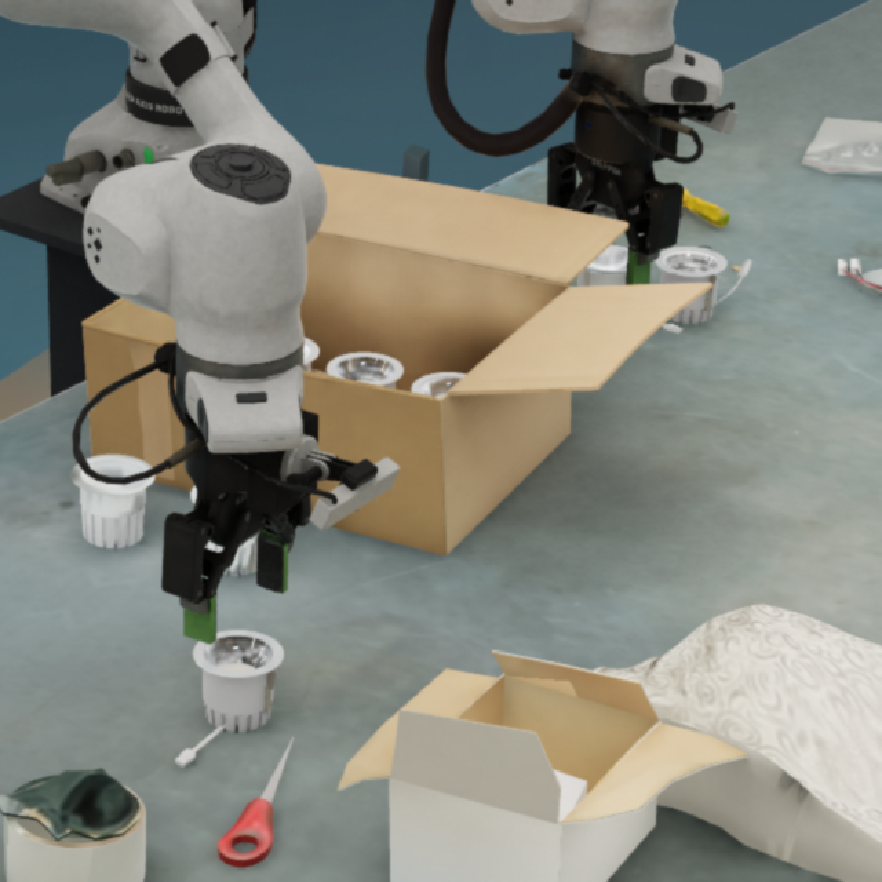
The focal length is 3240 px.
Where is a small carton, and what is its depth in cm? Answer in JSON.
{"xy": [469, 769], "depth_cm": 209.5}
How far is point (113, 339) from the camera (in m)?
2.639
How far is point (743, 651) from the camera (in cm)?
229.0
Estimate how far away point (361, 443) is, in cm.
256.1
